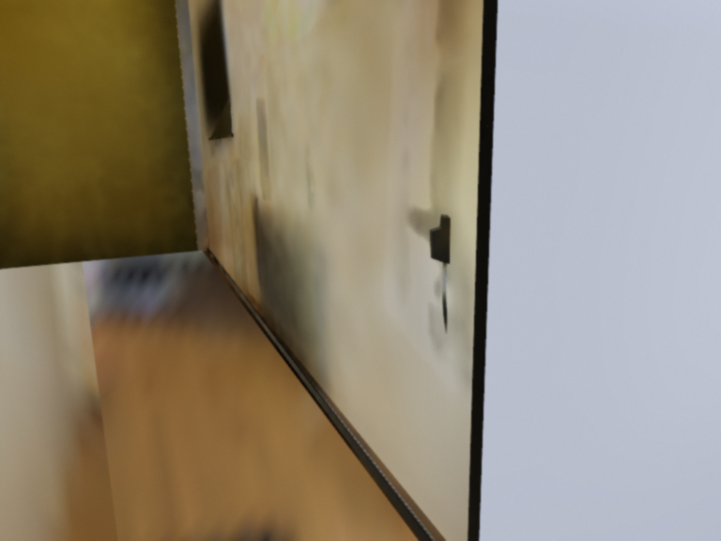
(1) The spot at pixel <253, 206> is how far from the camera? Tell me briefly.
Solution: About 9.6 ft from the camera.
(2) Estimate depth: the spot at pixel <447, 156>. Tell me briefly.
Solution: Roughly 3.6 ft from the viewpoint.
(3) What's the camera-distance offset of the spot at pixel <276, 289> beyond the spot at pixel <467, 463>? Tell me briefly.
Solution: The spot at pixel <276, 289> is 4.8 ft farther back.
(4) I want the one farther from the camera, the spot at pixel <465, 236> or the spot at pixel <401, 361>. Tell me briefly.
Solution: That would be the spot at pixel <401, 361>.
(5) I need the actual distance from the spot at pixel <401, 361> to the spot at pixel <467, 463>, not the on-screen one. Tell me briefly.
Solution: They're about 1.1 ft apart.
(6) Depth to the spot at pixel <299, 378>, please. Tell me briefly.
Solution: Somewhere near 7.2 ft.
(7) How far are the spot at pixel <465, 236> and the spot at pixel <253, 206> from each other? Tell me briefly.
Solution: About 6.6 ft.
